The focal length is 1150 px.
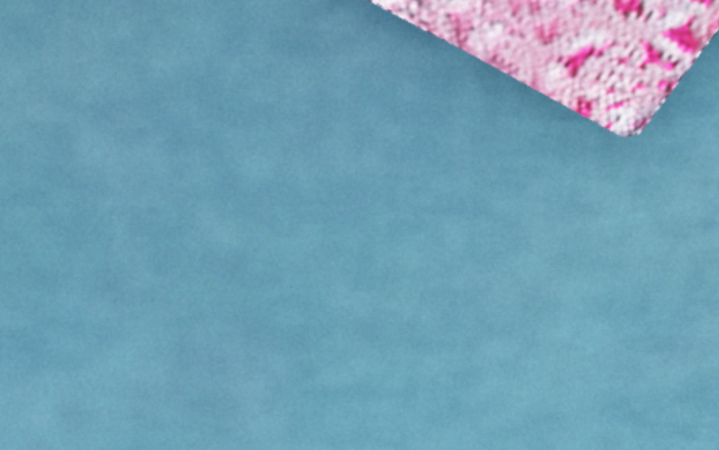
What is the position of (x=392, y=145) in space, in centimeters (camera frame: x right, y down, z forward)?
(0.9, -2.2, 31.4)

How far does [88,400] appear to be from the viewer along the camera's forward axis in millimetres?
353

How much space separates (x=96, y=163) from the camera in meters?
0.313

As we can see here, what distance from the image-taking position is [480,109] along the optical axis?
30.9 cm

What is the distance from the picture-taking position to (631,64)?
0.285m

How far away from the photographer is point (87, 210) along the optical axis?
0.320m

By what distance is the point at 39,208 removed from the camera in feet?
1.049

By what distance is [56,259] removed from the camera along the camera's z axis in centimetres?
32.8

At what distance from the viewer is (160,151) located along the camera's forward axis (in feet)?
1.024

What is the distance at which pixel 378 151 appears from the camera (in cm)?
31.4
